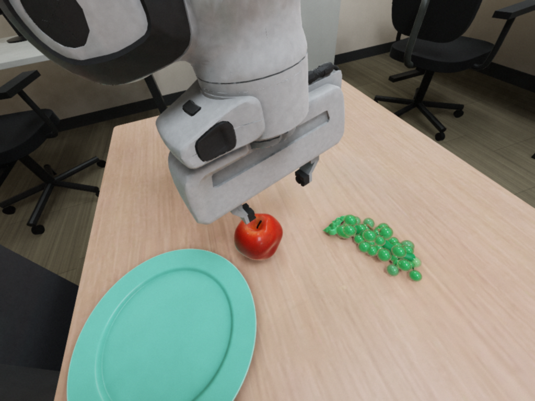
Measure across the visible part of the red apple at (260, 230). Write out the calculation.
True size ≈ 7.1 cm
Endpoints: (247, 257), (268, 214)
Size in the image = sqrt((268 - 247)^2 + (257 - 214)^2) = 48 px
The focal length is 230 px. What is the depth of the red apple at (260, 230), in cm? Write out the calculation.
Distance = focal length * true size / size in the image = 230 * 7.1 / 48 = 34.0 cm
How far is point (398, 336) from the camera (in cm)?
29.1
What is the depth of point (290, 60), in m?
0.15
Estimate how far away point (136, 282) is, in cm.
35.9
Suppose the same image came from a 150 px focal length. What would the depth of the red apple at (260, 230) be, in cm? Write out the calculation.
Distance = focal length * true size / size in the image = 150 * 7.1 / 48 = 22.2 cm
